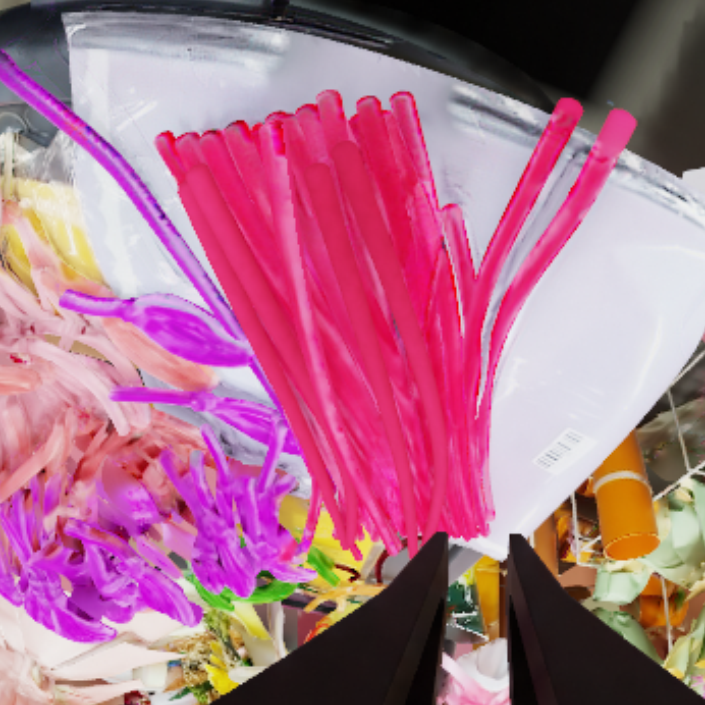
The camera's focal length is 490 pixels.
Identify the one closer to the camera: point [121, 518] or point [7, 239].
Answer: point [7, 239]
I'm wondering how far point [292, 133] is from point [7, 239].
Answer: about 20.5 cm
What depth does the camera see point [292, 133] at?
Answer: about 12.3 cm
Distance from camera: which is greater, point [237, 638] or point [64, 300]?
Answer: point [237, 638]
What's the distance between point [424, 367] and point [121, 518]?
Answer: about 24.3 cm
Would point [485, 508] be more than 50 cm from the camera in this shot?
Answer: no
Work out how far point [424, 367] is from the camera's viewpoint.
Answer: about 17.6 cm
